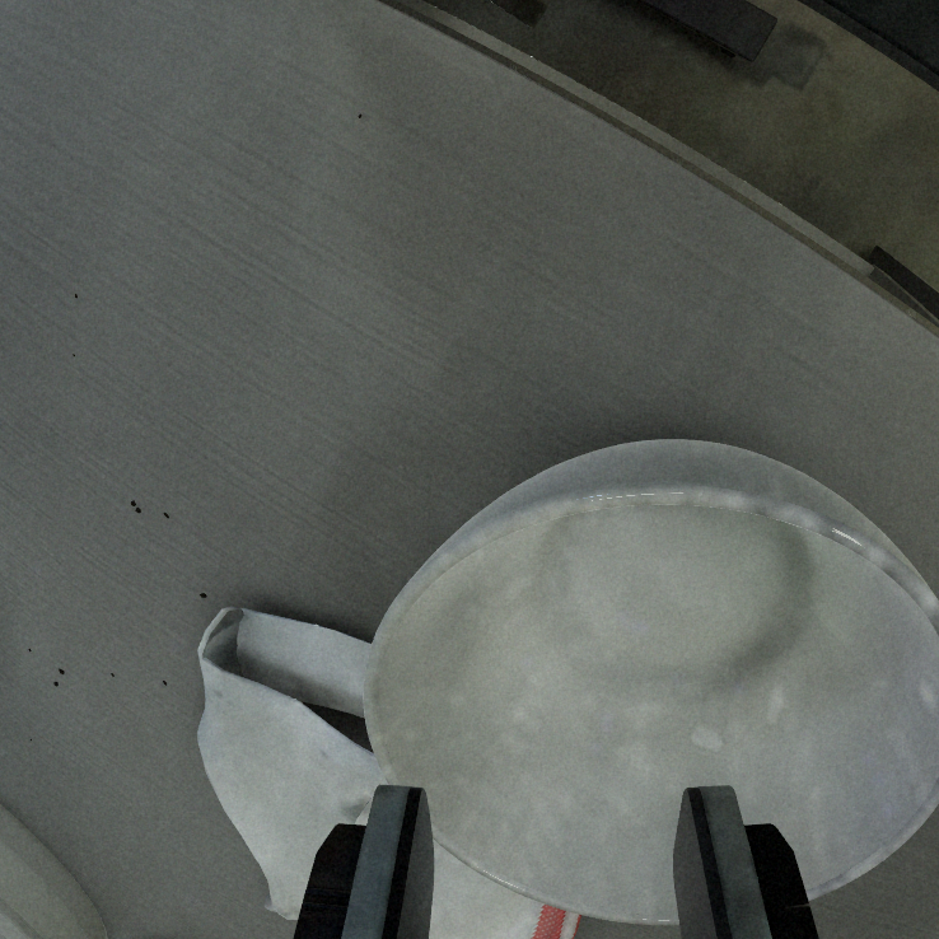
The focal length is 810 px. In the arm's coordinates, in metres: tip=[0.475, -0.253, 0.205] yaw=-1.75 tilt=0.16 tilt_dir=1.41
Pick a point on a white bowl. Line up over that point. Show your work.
White bowl: at (542, 719)
Spot straight below the gripper: (619, 484)
Error right in the image ≈ -0.017 m
Error up in the image ≈ -0.065 m
Image right, in the arm's axes = (cos(yaw), sin(yaw)) = (cos(-1.75), sin(-1.75)) = (-0.178, -0.984)
Image up, in the arm's axes = (-sin(yaw), cos(yaw)) = (0.984, -0.178)
Move = error right × image right + error up × image up = -0.017 × (-0.178, -0.984) + (-0.065) × (0.984, -0.178) = (-0.061, 0.028) m
Goal = tip + move = (0.475, -0.253) + (-0.061, 0.028) = (0.414, -0.225) m
Distance to move = √((-0.061)² + 0.028²) = 0.067 m
Lined up to begin with (within 0.02 m)? 0.067 ≥ 0.02, so no
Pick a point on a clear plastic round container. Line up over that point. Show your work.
Clear plastic round container: at (50, 895)
Spot straight below the gripper: (619, 484)
Error right in the image ≈ -0.310 m
Error up in the image ≈ -0.294 m
Image right, in the arm's axes = (cos(yaw), sin(yaw)) = (cos(-1.75), sin(-1.75)) = (-0.178, -0.984)
Image up, in the arm's axes = (-sin(yaw), cos(yaw)) = (0.984, -0.178)
Move = error right × image right + error up × image up = -0.310 × (-0.178, -0.984) + (-0.294) × (0.984, -0.178) = (-0.234, 0.357) m
Goal = tip + move = (0.475, -0.253) + (-0.234, 0.357) = (0.241, 0.104) m
Distance to move = √((-0.234)² + 0.357²) = 0.427 m
Lined up to begin with (within 0.02 m)? 0.427 ≥ 0.02, so no
